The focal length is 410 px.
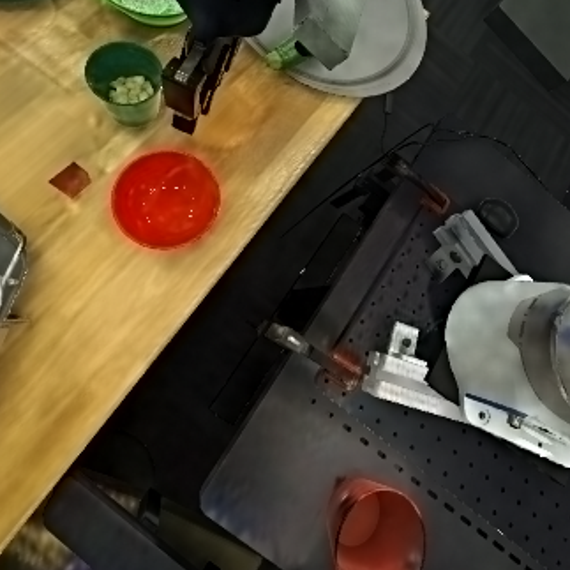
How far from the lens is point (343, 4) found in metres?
0.256

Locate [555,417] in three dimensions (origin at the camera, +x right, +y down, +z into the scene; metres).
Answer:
(0.254, 0.111, 0.404)

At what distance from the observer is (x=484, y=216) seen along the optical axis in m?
0.550

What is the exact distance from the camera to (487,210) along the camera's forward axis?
0.549 meters

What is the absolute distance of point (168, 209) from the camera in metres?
0.494

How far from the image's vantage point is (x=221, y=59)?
0.309 metres

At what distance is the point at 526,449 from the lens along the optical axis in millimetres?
498

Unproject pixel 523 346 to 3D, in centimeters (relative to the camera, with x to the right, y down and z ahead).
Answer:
(22.1, 4.8, 38.5)

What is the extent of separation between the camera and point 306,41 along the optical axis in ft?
0.780

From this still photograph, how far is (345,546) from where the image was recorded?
20.44 inches

